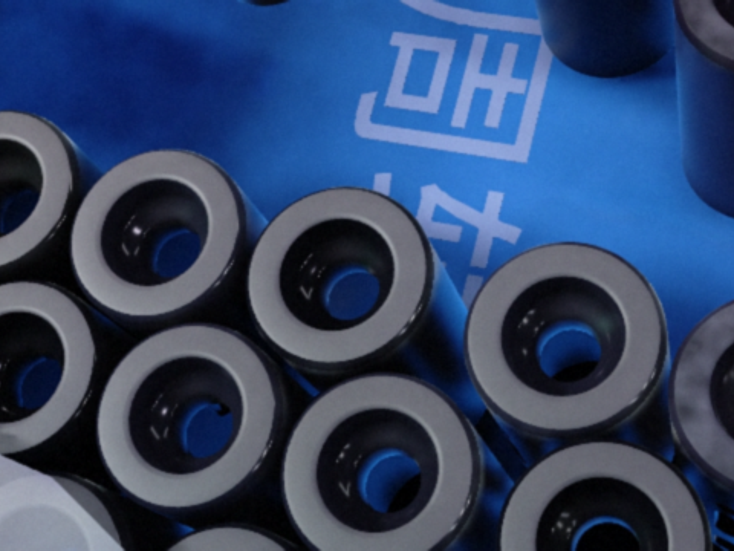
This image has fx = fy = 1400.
Operator: How far apart, point to point, are the point at 318,446 and the point at 496,120? (Unit: millimeters)
Robot: 182 millimeters
Operator: camera to the point at 318,446 distance pls
(Unit: millimeters)
Robot: 358 millimeters
Operator: Please determine how far apart the point at 413,368 and the point at 704,22 are. (Unit: millimeters)
Robot: 122 millimeters
Operator: What distance is the point at 496,120 from the camera at? (Unit: millimeters)
Robot: 500 millimeters
Operator: Tell me how far into the scene the point at 413,368 sits, measured from the camera. (Unit: millimeters)
Robot: 385 millimeters
Operator: What's the spatial distance between the point at 205,309 and the point at 220,458? (Unit: millimeters)
Robot: 44 millimeters
Operator: Quick one: the point at 321,20 nearer the lens than the point at 205,309? Yes or no?
Robot: No
